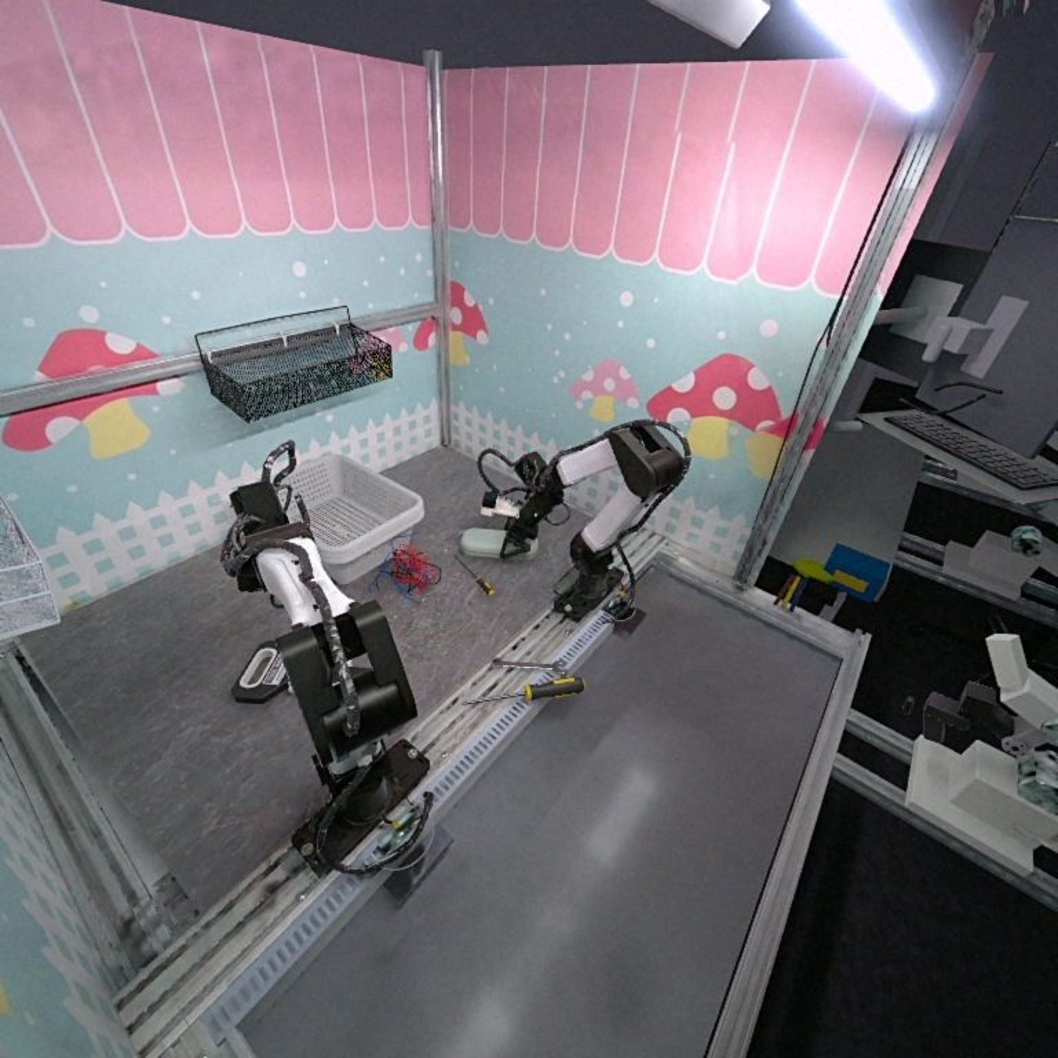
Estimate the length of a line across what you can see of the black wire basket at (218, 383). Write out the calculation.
Physical size ≈ 37.5 cm
Edges: (208, 383), (370, 334)
Size in pixels = √((370 − 208)² + (383 − 334)²) = 169 px
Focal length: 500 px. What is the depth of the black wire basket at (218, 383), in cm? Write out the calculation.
Distance from the camera = focal length × physical size / size in pixels = 500 × 37.5 / 169 = 110.9 cm
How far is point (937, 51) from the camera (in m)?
0.509
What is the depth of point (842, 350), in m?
0.887
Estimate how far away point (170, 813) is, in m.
0.722
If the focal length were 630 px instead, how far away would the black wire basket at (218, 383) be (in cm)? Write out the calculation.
Distance from the camera = focal length × physical size / size in pixels = 630 × 37.5 / 169 = 139.8 cm
